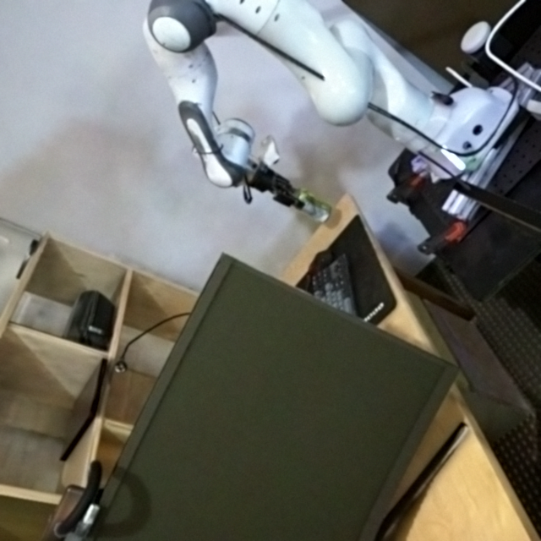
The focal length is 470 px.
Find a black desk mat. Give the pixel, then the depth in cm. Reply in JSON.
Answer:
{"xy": [374, 290], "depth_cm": 119.9}

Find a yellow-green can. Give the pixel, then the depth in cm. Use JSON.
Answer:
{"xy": [320, 211], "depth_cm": 140.3}

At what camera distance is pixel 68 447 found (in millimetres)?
1167

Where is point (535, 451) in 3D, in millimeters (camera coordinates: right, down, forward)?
(829, 567, 1483)

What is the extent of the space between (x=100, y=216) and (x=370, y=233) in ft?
3.54

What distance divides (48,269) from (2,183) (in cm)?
44.5

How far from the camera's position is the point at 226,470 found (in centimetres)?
67.2

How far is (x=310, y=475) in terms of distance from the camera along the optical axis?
0.71m

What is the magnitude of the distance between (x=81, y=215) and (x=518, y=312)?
167.5 cm

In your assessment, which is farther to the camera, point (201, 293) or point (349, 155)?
point (349, 155)

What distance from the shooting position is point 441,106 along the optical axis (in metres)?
0.98

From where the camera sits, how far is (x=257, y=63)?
1585mm

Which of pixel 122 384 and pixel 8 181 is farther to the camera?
pixel 8 181

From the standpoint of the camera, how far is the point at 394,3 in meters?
1.90

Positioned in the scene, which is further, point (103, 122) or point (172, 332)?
point (172, 332)

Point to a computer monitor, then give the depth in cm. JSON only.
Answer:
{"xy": [324, 428], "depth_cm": 70.5}

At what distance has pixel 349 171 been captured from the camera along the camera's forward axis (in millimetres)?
1856

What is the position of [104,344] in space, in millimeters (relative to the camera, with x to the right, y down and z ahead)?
(-456, 203, 1301)

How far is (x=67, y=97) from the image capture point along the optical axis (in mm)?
1577

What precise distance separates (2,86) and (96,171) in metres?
0.38
